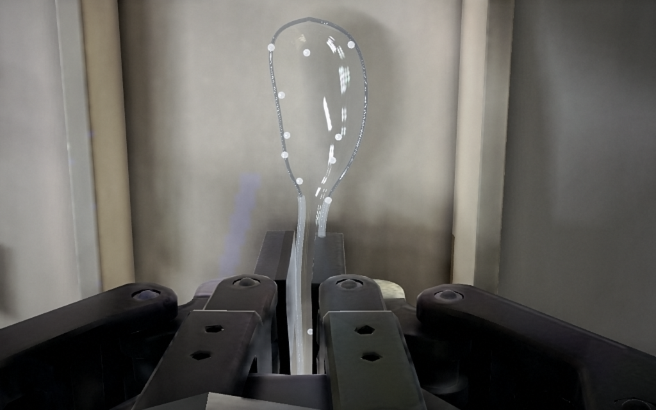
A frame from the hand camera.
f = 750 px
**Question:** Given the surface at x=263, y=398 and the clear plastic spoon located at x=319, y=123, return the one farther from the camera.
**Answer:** The clear plastic spoon located at x=319, y=123 is further.

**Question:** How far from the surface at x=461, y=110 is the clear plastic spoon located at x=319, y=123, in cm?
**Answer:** They're about 3.6 cm apart.

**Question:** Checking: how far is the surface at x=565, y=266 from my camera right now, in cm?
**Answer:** I'd estimate 20.3 cm.

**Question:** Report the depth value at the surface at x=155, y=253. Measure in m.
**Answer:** Estimated at 0.200 m.

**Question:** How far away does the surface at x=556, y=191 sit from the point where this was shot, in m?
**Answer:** Looks like 0.198 m.

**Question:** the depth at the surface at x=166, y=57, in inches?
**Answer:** About 7.4 in from the camera.

